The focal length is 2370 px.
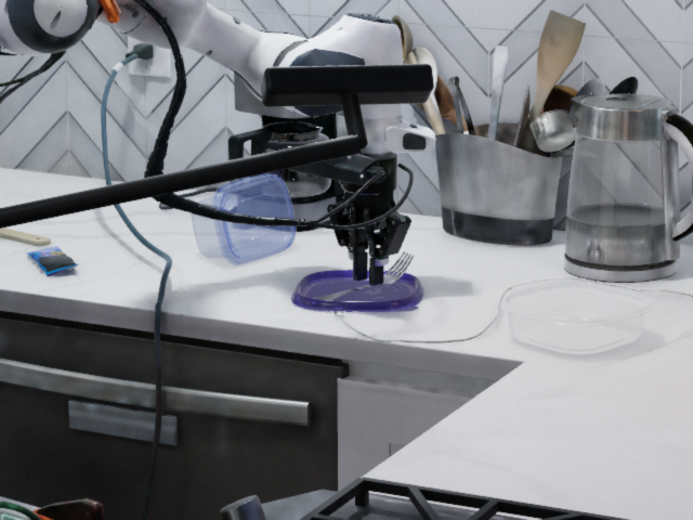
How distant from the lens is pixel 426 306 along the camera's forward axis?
122.93 inches

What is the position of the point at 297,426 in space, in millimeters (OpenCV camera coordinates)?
(-64, 215, 3067)

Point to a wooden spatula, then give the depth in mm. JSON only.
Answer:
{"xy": [561, 31], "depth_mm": 3369}

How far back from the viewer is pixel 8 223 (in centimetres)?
237.3

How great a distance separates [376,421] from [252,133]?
2.153ft

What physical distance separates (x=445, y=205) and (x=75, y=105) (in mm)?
717

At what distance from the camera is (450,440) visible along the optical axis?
8.515ft

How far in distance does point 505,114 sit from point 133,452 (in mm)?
776

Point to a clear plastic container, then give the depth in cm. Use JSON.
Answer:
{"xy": [565, 304], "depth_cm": 305.0}

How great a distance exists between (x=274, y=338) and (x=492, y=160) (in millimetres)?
532

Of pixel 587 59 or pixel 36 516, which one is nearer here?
pixel 36 516

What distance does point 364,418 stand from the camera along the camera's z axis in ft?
9.896

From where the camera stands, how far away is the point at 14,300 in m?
3.209

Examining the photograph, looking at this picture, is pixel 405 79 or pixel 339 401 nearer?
pixel 405 79

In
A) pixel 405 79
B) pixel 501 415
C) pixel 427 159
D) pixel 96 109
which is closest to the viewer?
pixel 405 79

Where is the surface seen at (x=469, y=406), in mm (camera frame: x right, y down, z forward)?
(140, 168, 2709)

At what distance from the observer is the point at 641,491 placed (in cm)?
243.7

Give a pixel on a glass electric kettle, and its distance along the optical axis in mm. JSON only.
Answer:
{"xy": [620, 174], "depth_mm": 3200}

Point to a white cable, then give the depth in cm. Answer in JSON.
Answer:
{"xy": [338, 314], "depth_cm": 306.5}

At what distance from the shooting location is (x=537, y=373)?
9.293 ft

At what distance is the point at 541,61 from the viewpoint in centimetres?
337.9
